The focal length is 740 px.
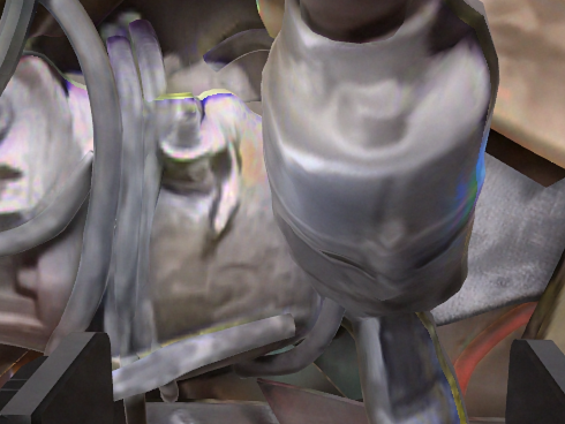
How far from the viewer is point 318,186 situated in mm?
181

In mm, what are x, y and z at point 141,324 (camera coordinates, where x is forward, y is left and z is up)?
(240, 46, -36)

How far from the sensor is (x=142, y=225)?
233mm

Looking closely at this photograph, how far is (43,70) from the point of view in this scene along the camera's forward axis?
235 mm

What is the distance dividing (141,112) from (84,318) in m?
0.068

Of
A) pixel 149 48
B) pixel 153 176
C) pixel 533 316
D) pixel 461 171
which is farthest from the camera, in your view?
pixel 533 316

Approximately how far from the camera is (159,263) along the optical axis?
9.53 inches

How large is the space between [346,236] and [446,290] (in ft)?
0.217

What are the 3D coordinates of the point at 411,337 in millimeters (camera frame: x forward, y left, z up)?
(253, -44, -43)

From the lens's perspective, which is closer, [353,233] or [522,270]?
[353,233]

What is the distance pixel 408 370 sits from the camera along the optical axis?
25.0 cm

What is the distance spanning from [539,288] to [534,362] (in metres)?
0.162

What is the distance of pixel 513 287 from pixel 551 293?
16 millimetres

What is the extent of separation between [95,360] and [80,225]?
0.107m

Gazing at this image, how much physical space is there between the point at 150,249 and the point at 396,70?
0.356ft

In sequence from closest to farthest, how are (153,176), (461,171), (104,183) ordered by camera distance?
(461,171), (104,183), (153,176)

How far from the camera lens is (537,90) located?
0.730ft

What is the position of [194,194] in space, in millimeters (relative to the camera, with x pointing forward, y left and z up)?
(246, 29, 6)

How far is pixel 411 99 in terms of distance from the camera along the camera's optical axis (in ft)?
0.571

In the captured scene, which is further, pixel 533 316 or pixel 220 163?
pixel 533 316

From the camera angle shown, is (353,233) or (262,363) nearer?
(353,233)

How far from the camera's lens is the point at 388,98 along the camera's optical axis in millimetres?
172

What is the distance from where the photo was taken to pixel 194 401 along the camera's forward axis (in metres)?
0.324
